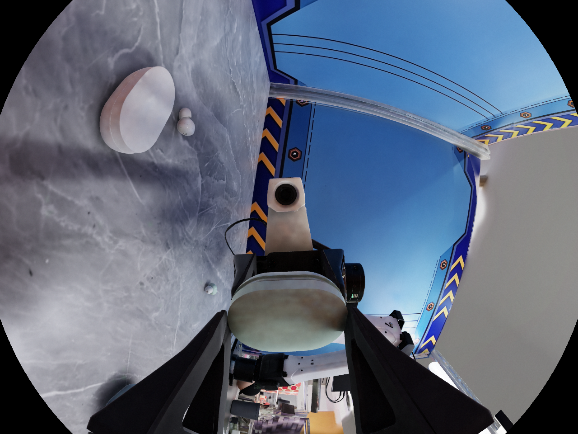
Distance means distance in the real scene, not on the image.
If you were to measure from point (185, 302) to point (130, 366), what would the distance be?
12.3 centimetres

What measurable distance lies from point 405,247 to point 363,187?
0.281 meters

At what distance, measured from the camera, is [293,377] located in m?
0.367

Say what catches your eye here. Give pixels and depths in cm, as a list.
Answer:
- white earbud (187, 129): 16.4 cm
- light green charging case (285, 318): 8.8 cm
- white charging case (132, 101): 7.7 cm
- dark grey container (240, 409): 54.6 cm

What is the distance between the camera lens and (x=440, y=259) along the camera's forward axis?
69.7 centimetres

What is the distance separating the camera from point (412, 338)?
0.741 meters

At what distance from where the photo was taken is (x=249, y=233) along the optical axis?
699mm

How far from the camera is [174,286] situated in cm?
20.3

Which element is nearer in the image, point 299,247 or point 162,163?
point 162,163

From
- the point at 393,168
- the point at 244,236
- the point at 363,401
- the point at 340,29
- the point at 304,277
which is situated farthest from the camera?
the point at 393,168

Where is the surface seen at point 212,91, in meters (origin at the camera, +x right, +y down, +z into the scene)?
(-0.093, -0.152, 0.213)

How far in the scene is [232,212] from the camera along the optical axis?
1.371ft

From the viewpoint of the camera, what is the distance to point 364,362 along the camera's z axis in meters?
0.075

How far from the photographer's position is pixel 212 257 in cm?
32.3

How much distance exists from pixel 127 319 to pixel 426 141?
914 mm

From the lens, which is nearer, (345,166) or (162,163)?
(162,163)

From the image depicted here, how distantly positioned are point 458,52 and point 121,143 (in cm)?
57.3

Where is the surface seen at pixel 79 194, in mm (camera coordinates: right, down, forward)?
(-114, -12, 74)
